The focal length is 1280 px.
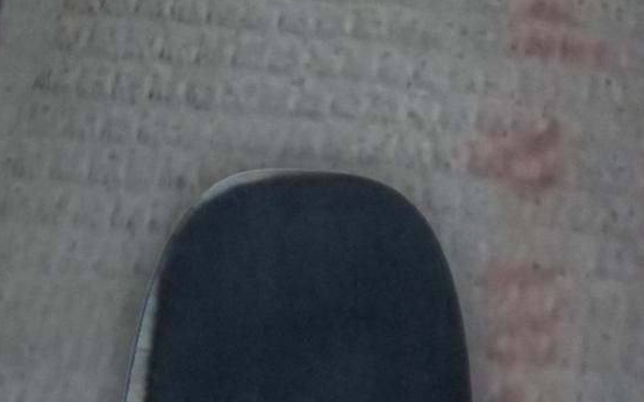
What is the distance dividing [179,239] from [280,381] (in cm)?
3.4

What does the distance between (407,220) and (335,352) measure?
3.1 cm

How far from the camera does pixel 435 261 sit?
0.790 ft

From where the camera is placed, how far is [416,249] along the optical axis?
0.787 feet

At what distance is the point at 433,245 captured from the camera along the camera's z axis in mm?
243

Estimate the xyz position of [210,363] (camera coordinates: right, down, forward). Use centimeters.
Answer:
(-2.0, 2.9, 22.7)

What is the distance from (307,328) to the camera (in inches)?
9.04

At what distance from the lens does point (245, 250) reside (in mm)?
236

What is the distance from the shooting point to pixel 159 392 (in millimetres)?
226

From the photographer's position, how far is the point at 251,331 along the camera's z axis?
229mm

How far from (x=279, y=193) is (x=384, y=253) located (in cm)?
2.3

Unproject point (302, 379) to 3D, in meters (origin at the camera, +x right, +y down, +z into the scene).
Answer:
(-0.003, 0.032, 0.226)

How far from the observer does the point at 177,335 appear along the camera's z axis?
0.230 m

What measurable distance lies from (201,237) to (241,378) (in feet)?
0.094

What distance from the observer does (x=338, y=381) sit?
22.6 cm

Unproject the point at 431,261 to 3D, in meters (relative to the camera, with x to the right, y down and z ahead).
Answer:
(0.021, 0.011, 0.240)
